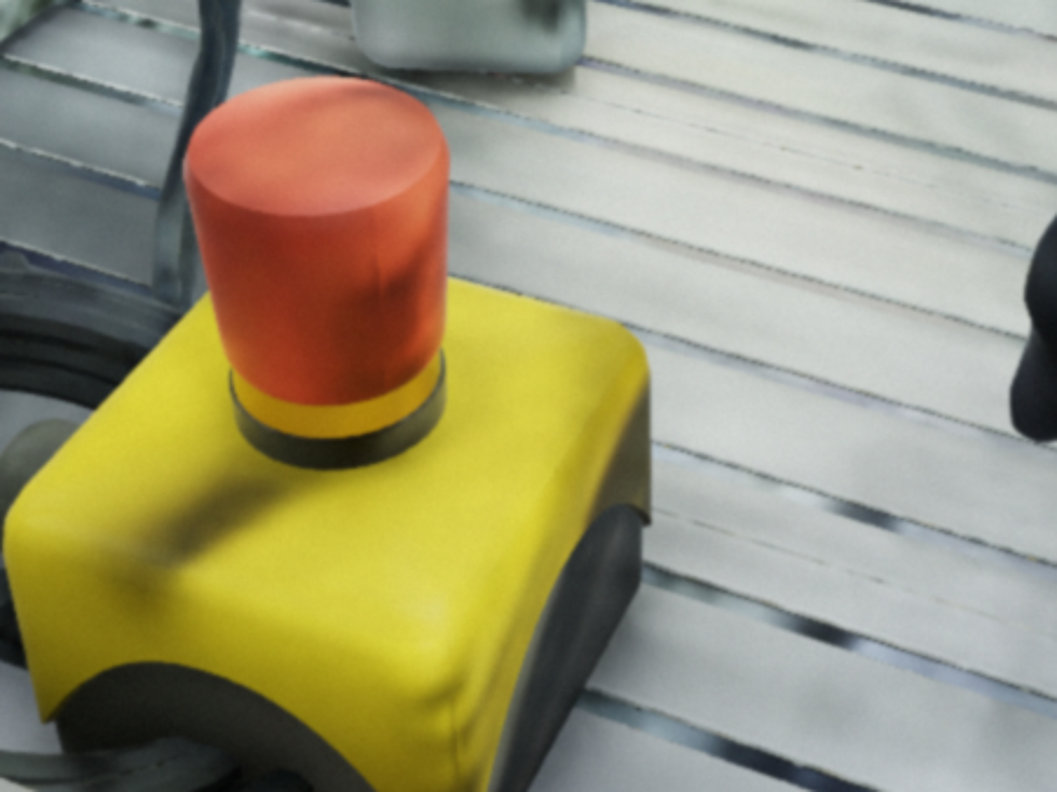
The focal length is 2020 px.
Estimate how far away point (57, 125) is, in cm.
45.8
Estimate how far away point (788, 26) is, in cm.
50.3
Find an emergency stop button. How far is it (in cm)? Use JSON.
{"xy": [399, 572], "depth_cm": 26.9}
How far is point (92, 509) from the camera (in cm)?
27.8
